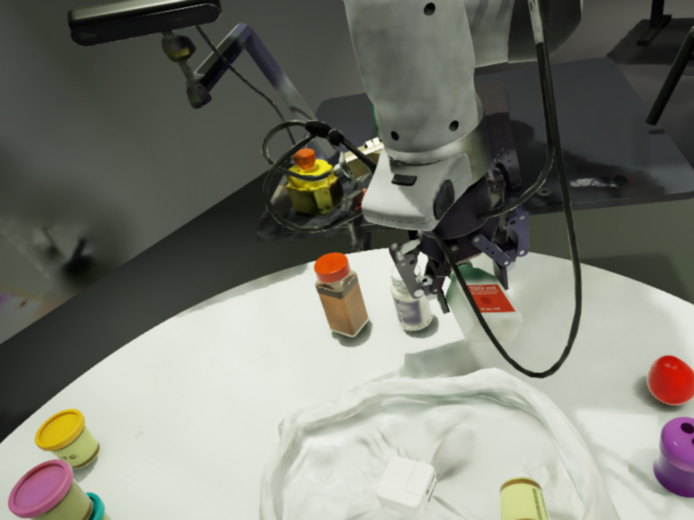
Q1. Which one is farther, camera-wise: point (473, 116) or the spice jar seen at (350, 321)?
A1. the spice jar seen at (350, 321)

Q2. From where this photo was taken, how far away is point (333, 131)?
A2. ~45.4 cm

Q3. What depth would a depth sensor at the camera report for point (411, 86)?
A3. ~36.4 cm

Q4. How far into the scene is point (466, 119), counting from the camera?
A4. ~39.3 cm

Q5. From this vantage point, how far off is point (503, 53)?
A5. ~42.5 cm

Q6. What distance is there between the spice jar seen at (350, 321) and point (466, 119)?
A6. ~34.8 cm

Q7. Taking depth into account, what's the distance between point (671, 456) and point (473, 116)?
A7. ~32.5 cm

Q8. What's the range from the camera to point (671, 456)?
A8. ~41.3 cm

